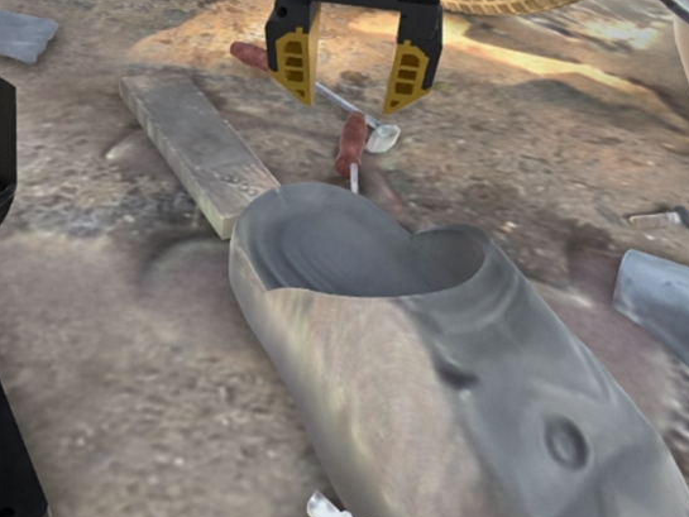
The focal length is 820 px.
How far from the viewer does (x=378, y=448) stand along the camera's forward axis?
300 millimetres

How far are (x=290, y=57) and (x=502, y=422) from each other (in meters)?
0.282

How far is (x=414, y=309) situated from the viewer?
30.6 centimetres

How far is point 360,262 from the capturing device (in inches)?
16.33

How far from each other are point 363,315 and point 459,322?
36 mm

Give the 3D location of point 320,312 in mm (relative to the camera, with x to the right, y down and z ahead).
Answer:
(-10, 22, 333)

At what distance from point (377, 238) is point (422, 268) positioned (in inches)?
1.27

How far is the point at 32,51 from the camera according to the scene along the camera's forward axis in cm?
62.0

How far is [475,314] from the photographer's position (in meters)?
0.312

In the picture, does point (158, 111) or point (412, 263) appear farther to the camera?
point (158, 111)

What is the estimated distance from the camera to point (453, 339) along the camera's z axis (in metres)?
0.304

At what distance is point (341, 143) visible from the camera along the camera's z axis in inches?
21.59

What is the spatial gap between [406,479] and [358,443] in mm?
23

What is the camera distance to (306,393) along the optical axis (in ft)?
1.148

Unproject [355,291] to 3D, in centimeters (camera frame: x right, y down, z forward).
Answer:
(0.5, 1.6, 40.1)

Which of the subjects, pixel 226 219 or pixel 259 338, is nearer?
pixel 259 338

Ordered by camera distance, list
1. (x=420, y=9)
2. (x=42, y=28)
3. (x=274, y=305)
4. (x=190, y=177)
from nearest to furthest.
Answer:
(x=274, y=305) → (x=420, y=9) → (x=190, y=177) → (x=42, y=28)
